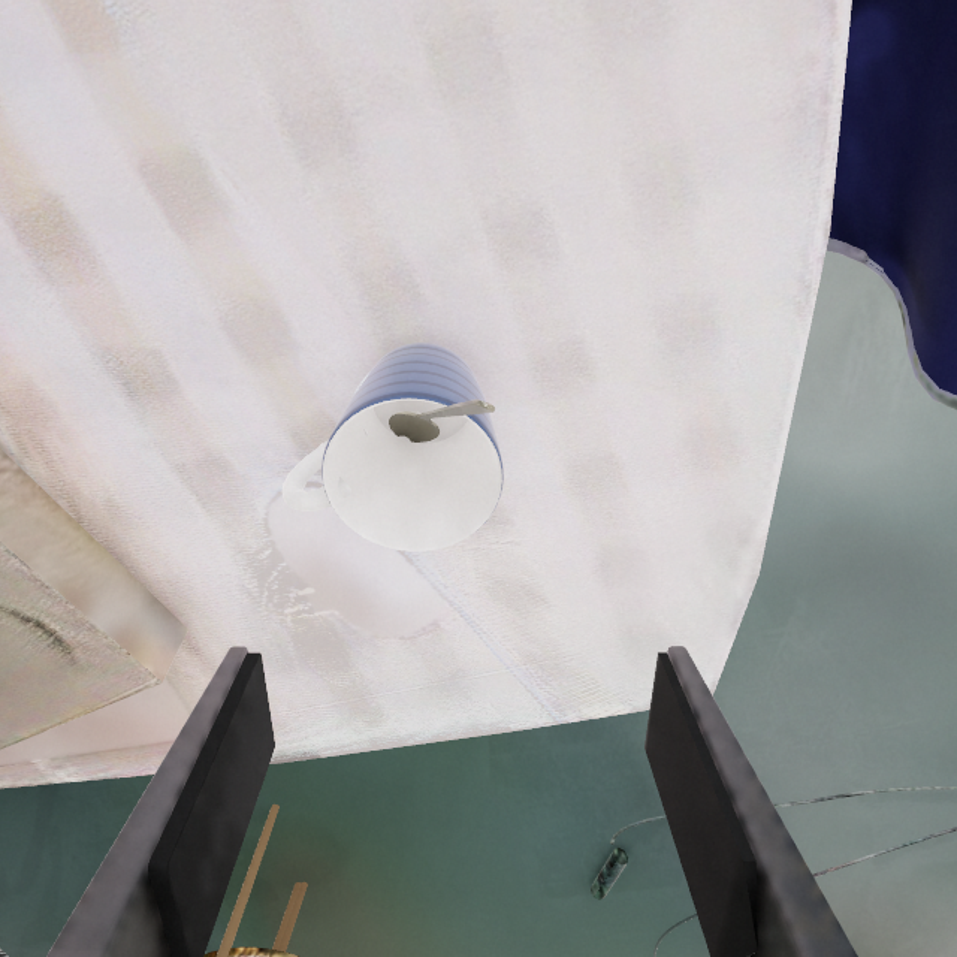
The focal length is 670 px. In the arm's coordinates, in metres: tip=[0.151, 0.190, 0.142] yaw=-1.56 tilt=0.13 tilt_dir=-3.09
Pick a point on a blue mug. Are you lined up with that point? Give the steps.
Blue mug: pixel (465, 485)
Spot straight below the gripper: (460, 375)
Offset right in the picture ≈ 0.002 m
Offset up in the picture ≈ -0.053 m
Picture right, in the arm's axes = (cos(yaw), sin(yaw)) = (cos(-1.56), sin(-1.56)) = (0.011, -1.000)
Picture up, in the arm's axes = (-sin(yaw), cos(yaw)) = (1.000, 0.011)
Move = offset right · picture right + offset up · picture up = 0.002 · (0.011, -1.000) + (-0.053) · (1.000, 0.011) = (-0.053, -0.003) m
Target = tip + move = (0.151, 0.190) + (-0.053, -0.003) = (0.098, 0.187) m
Distance to move = √((-0.053)² + (-0.003)²) = 0.053 m
Lined up (within 0.02 m)? 0.053 ≥ 0.02, so no
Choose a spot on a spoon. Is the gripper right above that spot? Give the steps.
Spoon: pixel (413, 431)
Spot straight below the gripper: (460, 375)
Offset right in the picture ≈ -0.026 m
Offset up in the picture ≈ -0.046 m
Picture right, in the arm's axes = (cos(yaw), sin(yaw)) = (cos(-1.56), sin(-1.56)) = (0.011, -1.000)
Picture up, in the arm's axes = (-sin(yaw), cos(yaw)) = (1.000, 0.011)
Move = offset right · picture right + offset up · picture up = -0.026 · (0.011, -1.000) + (-0.046) · (1.000, 0.011) = (-0.046, 0.025) m
Target = tip + move = (0.151, 0.190) + (-0.046, 0.025) = (0.105, 0.215) m
Distance to move = √((-0.046)² + 0.025²) = 0.052 m
Lined up (within 0.02 m)? 0.052 ≥ 0.02, so no
